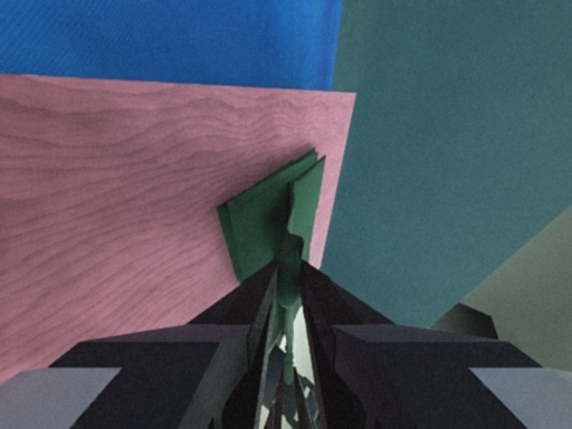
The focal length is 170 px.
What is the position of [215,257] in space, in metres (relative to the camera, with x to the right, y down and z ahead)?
(-0.049, 0.030, 0.116)

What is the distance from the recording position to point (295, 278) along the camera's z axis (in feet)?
0.281

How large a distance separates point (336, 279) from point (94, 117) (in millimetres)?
820

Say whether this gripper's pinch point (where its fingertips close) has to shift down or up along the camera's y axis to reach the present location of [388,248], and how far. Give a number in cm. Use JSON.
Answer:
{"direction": "down", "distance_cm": 7.2}

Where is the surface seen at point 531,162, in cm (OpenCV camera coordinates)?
(44.6, -9.5, 30.6)

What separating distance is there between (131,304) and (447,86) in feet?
1.730

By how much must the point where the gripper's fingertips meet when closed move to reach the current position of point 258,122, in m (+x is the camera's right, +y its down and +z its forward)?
(-0.019, -0.098, 0.006)

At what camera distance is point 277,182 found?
12.6 cm

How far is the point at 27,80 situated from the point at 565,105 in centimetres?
56.3

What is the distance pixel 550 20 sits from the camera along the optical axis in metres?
0.238

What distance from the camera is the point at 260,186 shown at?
0.112m

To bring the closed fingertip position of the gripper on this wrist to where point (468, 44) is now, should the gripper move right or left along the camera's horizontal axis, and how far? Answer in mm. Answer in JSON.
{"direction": "right", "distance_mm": 306}

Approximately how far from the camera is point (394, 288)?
0.601m

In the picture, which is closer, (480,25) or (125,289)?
(125,289)

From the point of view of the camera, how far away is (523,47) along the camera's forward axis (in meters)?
0.258

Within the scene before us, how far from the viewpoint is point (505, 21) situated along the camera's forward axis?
256mm

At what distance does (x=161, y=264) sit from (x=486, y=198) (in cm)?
56.8

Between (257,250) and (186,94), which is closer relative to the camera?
(186,94)

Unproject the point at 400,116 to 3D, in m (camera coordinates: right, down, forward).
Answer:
(0.253, -0.216, 0.371)

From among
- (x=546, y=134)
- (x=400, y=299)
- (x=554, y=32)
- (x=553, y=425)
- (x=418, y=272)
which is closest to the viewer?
(x=553, y=425)

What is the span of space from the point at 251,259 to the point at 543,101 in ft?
1.676

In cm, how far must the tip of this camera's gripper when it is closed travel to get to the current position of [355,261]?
61.6

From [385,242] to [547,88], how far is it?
0.406 m

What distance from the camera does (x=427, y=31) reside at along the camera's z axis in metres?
0.298

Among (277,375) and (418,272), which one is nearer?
(277,375)

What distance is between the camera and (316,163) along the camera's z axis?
0.171m

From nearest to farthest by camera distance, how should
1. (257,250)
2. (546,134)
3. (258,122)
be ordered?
(258,122)
(257,250)
(546,134)
